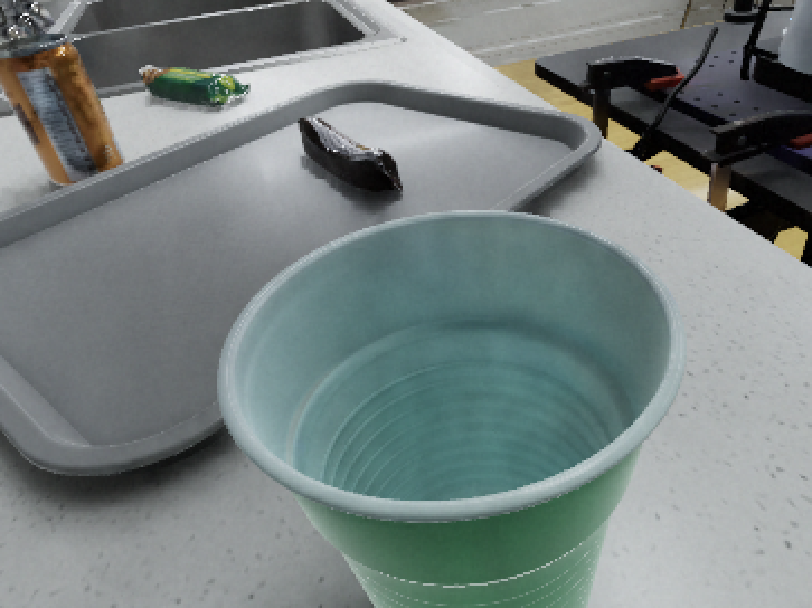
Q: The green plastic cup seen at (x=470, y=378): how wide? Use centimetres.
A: I'd estimate 8.3 centimeters.
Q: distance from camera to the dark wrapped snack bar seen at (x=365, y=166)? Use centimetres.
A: I'd estimate 41.6 centimeters.
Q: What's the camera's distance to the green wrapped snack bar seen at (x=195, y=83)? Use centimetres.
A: Somewhere near 62.1 centimeters.
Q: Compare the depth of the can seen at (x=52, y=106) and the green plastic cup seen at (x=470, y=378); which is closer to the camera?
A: Should be the green plastic cup.
